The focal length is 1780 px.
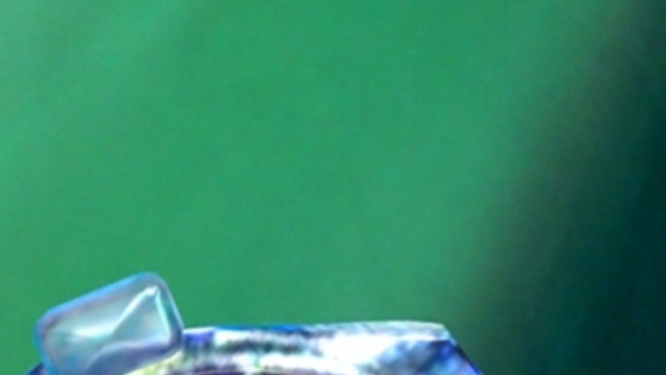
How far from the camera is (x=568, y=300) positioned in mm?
385

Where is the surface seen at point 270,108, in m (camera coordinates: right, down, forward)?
(-0.013, -0.016, 0.367)

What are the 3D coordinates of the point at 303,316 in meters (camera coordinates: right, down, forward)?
(-0.006, 0.025, 0.348)

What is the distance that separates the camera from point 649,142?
422 millimetres

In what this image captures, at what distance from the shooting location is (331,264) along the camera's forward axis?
0.357 meters

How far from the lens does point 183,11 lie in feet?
1.205

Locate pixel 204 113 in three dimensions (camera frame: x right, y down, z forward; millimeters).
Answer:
(-26, -15, 358)

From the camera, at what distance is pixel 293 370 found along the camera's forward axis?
14.6cm

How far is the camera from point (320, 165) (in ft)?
1.205

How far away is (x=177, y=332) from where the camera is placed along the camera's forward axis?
0.145 metres

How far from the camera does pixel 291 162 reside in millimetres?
364

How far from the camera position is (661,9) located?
44.7cm
